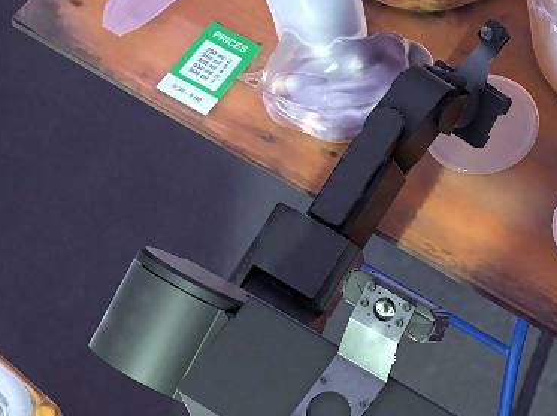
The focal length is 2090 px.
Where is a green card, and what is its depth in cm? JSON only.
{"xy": [202, 61], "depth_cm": 265.3}
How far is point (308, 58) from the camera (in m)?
2.59
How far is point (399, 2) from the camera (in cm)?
264.9
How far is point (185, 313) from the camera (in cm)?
187.2
